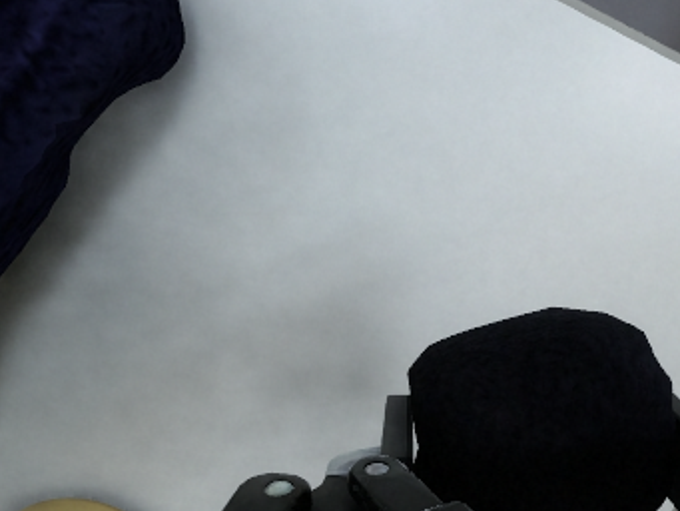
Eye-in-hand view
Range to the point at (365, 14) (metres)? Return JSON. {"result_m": 0.240}
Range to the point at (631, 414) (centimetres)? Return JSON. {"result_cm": 11.5}
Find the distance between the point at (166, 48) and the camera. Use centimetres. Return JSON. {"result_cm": 23.3}
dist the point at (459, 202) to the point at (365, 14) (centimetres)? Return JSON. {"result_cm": 8.4}
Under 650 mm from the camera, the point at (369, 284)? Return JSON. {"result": true}
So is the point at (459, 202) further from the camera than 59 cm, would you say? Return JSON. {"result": false}
